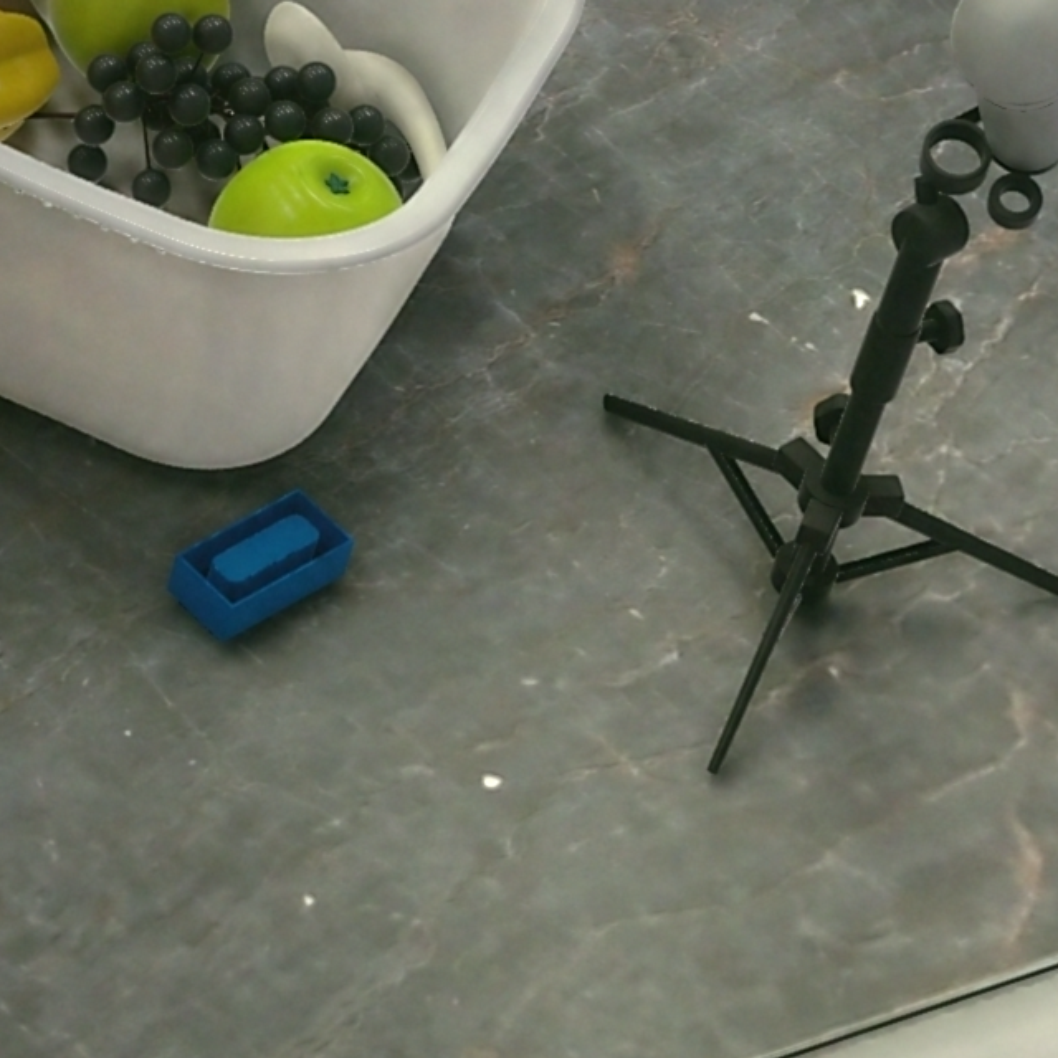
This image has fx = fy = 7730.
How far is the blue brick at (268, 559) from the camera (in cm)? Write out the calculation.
Physical size ≈ 6.8 cm
Endpoints: (183, 607), (335, 522)
Size in the image = sqrt((335 - 183)^2 + (607 - 522)^2) = 174 px
Distance = focal length * physical size / size in the image = 7730 * 6.8 / 174 = 302.1 cm
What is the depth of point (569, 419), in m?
3.014
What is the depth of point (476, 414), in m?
3.002
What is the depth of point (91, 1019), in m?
2.748
